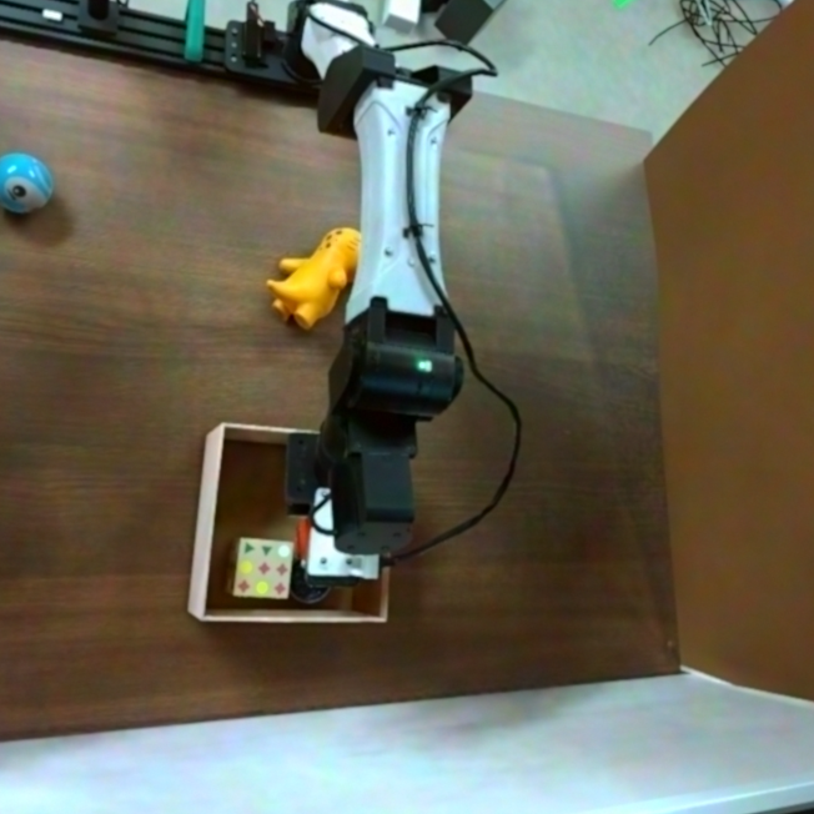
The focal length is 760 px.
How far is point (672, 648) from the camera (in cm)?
100.6
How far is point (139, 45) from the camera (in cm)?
88.5
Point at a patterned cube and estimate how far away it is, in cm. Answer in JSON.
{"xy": [251, 571], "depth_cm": 76.5}
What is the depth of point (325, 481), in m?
0.629
